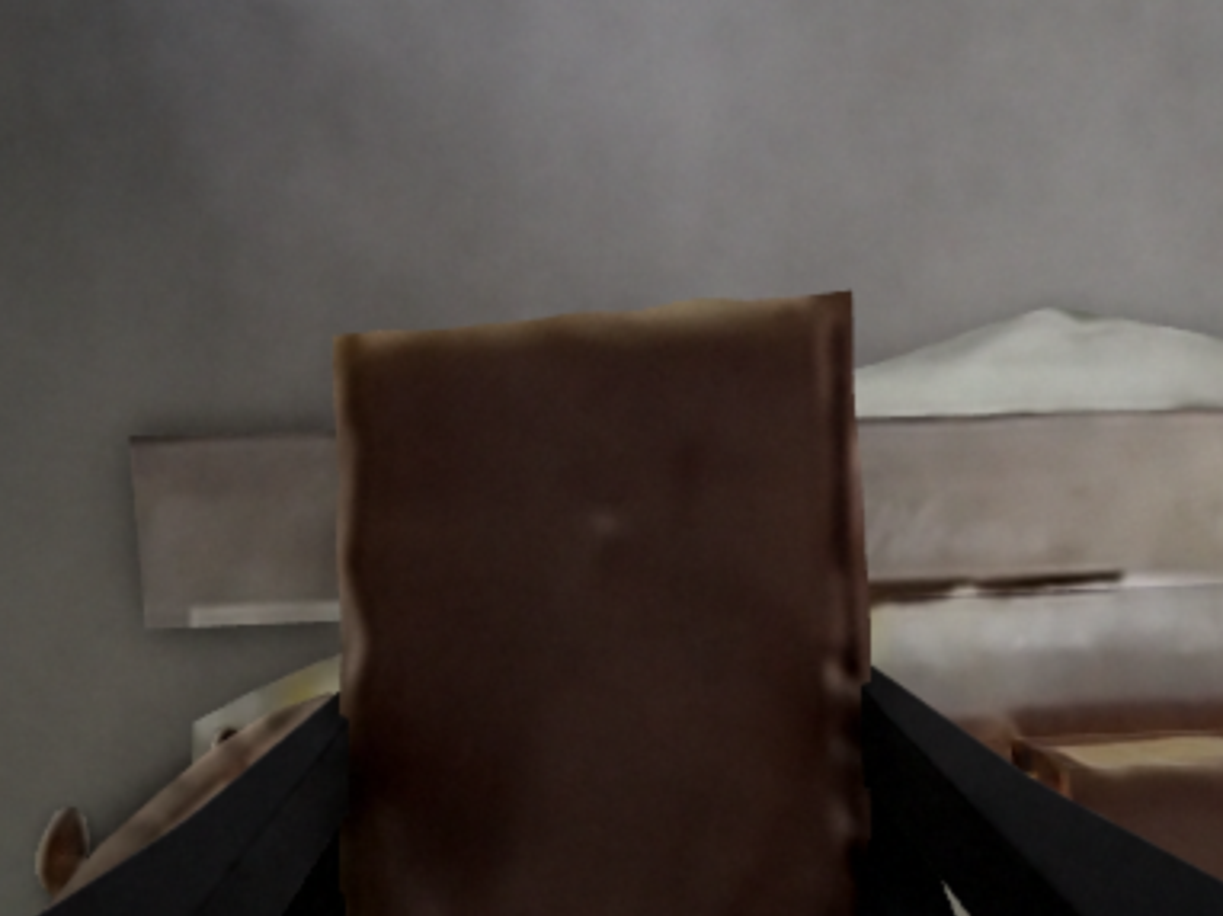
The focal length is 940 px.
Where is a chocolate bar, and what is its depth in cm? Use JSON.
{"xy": [702, 462], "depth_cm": 9.9}
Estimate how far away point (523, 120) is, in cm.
19.7
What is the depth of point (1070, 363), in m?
0.192
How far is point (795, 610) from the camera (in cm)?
9.9
